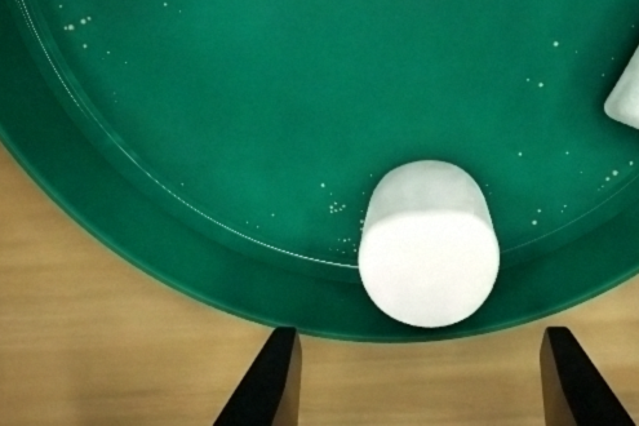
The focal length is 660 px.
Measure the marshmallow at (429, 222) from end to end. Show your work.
Physical size ≈ 3.8 cm
Edges: (429, 160), (429, 326)
Apparent size = 326 - 160 = 166 px
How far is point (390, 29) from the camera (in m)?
0.15
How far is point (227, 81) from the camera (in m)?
0.15
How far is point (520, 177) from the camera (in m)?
0.16
